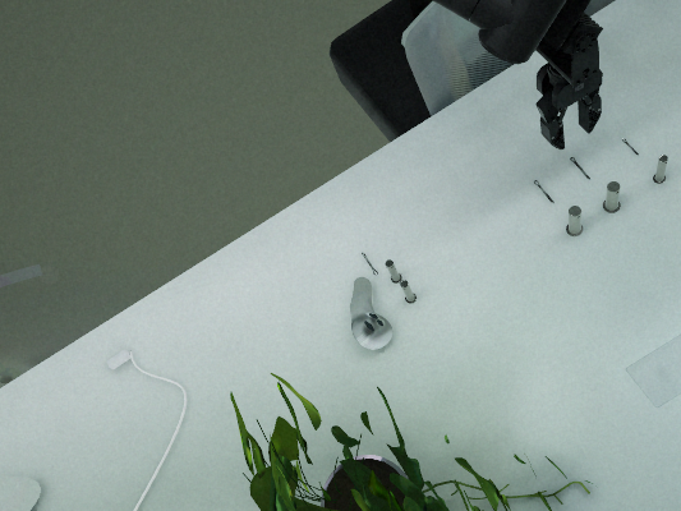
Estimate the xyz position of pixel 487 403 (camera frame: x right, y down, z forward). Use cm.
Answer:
(22.5, 22.7, 120.1)

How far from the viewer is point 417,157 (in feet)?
4.652

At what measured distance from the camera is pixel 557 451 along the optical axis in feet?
3.761

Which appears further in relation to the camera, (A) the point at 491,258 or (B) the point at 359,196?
(B) the point at 359,196

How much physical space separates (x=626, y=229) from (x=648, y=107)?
234 millimetres

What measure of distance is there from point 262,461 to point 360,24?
1556mm

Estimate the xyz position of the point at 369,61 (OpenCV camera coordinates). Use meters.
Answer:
(0.081, -0.537, 2.158)

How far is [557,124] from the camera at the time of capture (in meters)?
1.194

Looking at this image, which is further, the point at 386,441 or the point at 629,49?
the point at 629,49

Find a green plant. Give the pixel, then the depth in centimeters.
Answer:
[271, 486], 94.7 centimeters

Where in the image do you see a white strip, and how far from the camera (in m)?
(661, 371), 1.154 m

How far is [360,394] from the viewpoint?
125.8cm

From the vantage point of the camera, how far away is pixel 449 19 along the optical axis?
140.0 centimetres

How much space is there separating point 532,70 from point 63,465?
43.12 inches

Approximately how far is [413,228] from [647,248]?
0.377 m

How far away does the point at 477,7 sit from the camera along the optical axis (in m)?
0.967

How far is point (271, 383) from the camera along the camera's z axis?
130.4cm

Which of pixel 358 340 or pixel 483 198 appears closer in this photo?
pixel 358 340

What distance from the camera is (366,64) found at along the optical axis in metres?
2.158

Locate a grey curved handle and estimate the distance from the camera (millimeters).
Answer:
(373, 330), 1254 millimeters
